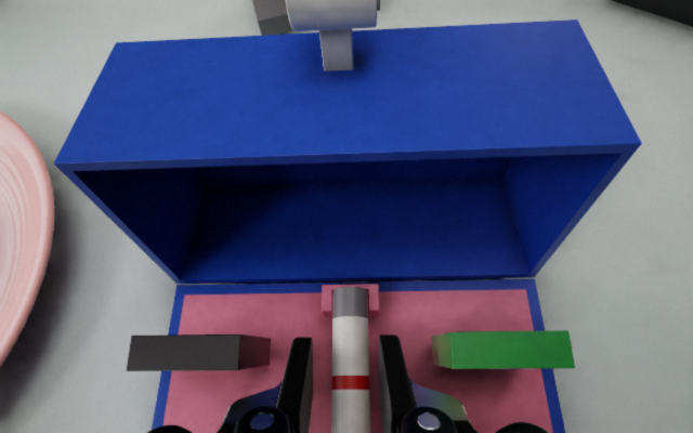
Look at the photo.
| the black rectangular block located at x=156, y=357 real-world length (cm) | 4.2 |
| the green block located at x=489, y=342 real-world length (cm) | 4.0 |
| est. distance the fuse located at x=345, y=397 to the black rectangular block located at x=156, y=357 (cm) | 5.5 |
